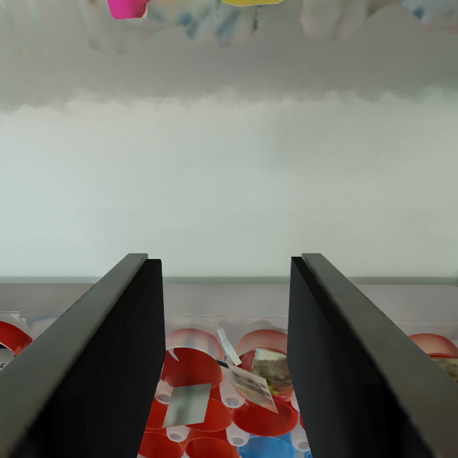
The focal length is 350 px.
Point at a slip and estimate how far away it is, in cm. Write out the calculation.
Position in the image: (189, 402)
Edge pixels: (184, 386), (188, 424)
Size in the image = sqrt((188 - 184)^2 + (424 - 386)^2) = 38 px
Actual size ≈ 1.6 cm
Distance = focal length * actual size / size in the image = 350 * 1.6 / 38 = 14.7 cm
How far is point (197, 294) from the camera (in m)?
0.159
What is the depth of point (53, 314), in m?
0.158
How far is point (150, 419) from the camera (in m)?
0.180
